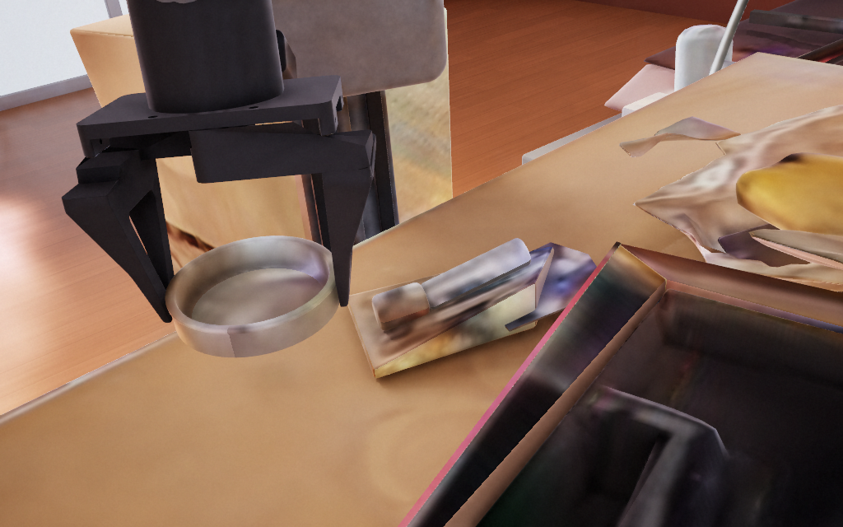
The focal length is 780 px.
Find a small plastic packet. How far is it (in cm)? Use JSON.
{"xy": [417, 335], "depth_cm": 52.7}
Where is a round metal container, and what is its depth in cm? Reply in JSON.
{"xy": [219, 314], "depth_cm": 37.2}
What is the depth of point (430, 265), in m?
0.637
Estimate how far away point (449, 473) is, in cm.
32.2
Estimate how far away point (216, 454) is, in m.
0.468
